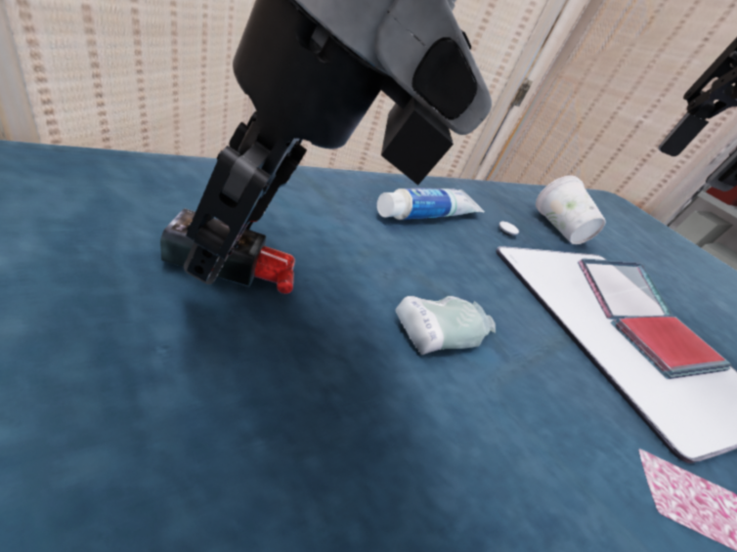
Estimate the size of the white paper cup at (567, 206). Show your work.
True size ≈ 10.2 cm
Edges: (554, 185), (588, 241)
Size in the image = √((588 - 554)² + (241 - 185)²) = 66 px
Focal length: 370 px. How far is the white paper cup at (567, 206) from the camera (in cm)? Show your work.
Distance from the camera = focal length × true size / size in the image = 370 × 10.2 / 66 = 57.2 cm
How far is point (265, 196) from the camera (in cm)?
22.7
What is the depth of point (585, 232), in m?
0.573
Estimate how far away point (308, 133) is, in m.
0.197
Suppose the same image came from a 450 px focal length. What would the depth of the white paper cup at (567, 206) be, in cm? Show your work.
Distance from the camera = focal length × true size / size in the image = 450 × 10.2 / 66 = 69.5 cm
